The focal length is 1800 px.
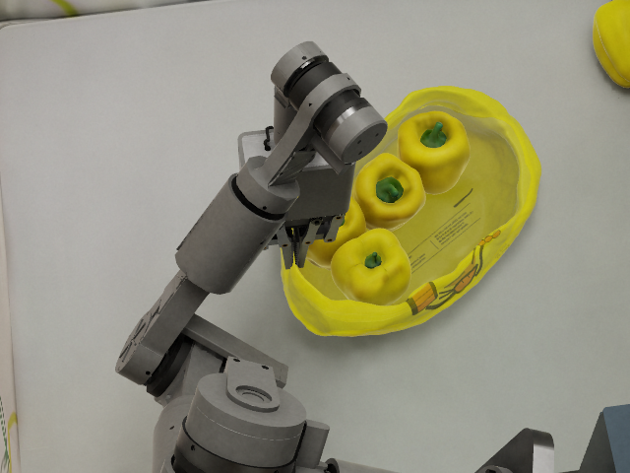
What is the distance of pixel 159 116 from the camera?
1.890m

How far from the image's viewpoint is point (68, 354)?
1.773 meters

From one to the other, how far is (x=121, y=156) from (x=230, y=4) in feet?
0.710

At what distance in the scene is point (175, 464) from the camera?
116.7 centimetres

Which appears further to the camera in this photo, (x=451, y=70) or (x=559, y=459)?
(x=451, y=70)

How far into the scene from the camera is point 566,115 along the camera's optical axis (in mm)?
1884

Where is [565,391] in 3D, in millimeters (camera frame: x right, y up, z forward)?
(244, -151, 1749)

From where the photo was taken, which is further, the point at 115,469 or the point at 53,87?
the point at 53,87

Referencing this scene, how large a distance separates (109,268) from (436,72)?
40.6 cm

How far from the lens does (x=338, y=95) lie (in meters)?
1.375

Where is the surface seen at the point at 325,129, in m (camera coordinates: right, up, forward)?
(0.008, 0.082, 1.376)

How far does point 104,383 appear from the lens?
1758mm

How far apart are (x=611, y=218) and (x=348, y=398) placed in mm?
332

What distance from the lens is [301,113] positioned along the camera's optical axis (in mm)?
1386

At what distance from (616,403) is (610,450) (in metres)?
0.585

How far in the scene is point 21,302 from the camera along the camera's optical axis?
70.79 inches

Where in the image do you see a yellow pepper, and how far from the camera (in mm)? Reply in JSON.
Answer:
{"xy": [430, 153], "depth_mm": 1775}
